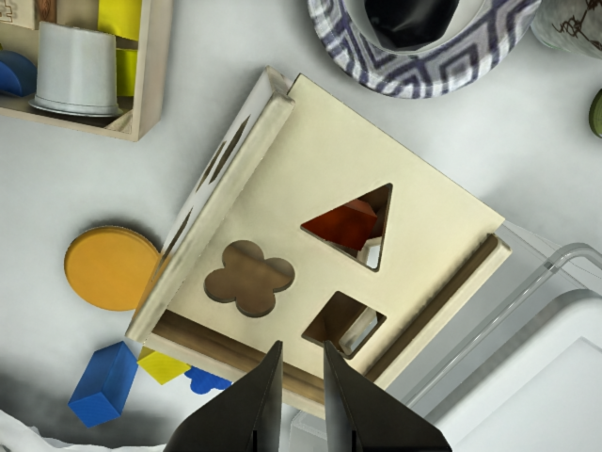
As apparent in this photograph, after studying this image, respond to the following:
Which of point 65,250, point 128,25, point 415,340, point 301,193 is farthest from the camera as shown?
point 65,250

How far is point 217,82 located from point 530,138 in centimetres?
24.5

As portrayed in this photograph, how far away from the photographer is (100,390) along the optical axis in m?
0.326

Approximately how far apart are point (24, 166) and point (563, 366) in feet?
1.281

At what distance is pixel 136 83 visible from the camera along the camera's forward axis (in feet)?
0.769

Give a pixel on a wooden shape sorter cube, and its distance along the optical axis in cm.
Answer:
(245,295), 28.8 cm

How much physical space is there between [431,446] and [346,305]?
20.8 cm

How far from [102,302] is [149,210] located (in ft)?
0.279

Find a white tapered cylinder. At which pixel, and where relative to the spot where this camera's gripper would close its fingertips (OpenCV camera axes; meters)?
[72, 60], offset (-0.125, -0.142, 0.056)

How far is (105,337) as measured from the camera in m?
0.376

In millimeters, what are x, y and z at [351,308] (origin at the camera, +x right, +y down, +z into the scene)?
(35, 58, 296)

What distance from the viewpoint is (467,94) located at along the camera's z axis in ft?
1.036

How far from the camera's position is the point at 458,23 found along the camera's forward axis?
0.290 m

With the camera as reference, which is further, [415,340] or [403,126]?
[403,126]

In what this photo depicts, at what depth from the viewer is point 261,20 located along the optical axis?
0.282 m

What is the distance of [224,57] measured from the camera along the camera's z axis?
290mm

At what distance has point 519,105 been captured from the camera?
0.323 meters

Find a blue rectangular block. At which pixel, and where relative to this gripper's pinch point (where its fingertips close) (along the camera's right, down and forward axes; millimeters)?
[100,399], offset (-156, 81, 153)

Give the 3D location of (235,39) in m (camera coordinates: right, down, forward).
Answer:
(-0.044, -0.126, 0.286)

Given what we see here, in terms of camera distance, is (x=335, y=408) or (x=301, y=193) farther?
(x=301, y=193)
